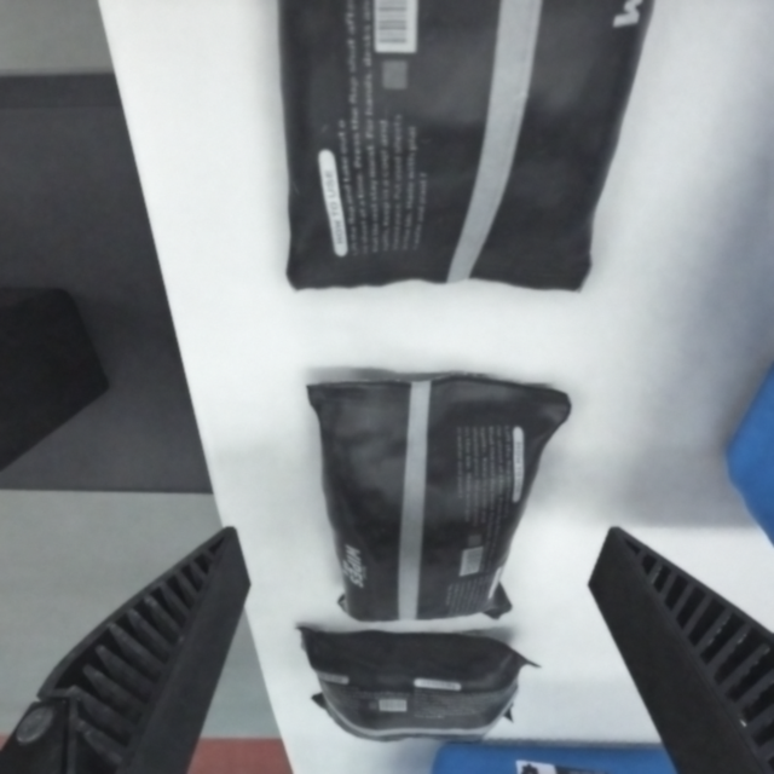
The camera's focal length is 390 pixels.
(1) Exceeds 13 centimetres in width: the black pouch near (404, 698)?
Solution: No
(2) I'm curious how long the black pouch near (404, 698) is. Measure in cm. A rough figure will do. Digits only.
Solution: 11
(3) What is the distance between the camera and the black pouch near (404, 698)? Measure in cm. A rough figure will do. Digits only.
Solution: 20
